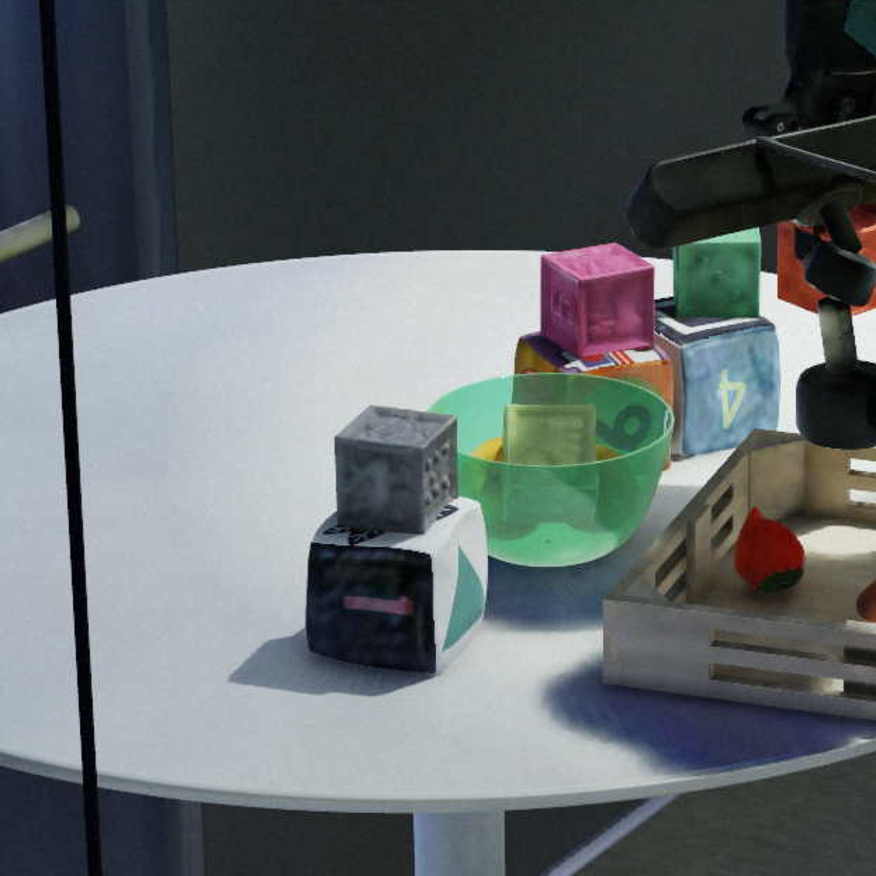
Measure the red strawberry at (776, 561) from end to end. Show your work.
Real span ≈ 4.4 cm
Opposite edges: (737, 537), (801, 577)
Span in pixels = √((801 - 737)² + (577 - 537)²) = 75 px
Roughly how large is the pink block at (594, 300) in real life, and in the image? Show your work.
Real span ≈ 7.5 cm
Opposite edges: (539, 300), (653, 300)
Span in pixels = 653 - 539 = 114 px
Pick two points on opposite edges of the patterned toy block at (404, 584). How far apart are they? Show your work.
Real span ≈ 10.4 cm
Opposite edges: (306, 584), (486, 584)
Span in pixels = 486 - 306 = 180 px
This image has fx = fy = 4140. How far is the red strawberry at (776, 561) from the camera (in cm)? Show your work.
Distance from the camera = focal length · real span / span in pixels = 4140 · 4.4 / 75 = 242.9 cm
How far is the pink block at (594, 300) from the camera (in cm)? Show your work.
Distance from the camera = focal length · real span / span in pixels = 4140 · 7.5 / 114 = 272.4 cm
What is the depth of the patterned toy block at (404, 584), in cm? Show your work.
Distance from the camera = focal length · real span / span in pixels = 4140 · 10.4 / 180 = 239.2 cm
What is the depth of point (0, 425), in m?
2.692
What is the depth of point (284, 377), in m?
2.777
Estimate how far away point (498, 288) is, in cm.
294.9
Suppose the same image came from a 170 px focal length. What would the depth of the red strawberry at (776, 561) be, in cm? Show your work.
Distance from the camera = focal length · real span / span in pixels = 170 · 4.4 / 75 = 10.0 cm
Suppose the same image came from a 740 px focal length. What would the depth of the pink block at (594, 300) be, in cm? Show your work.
Distance from the camera = focal length · real span / span in pixels = 740 · 7.5 / 114 = 48.7 cm
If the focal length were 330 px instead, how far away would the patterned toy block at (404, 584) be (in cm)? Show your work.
Distance from the camera = focal length · real span / span in pixels = 330 · 10.4 / 180 = 19.1 cm
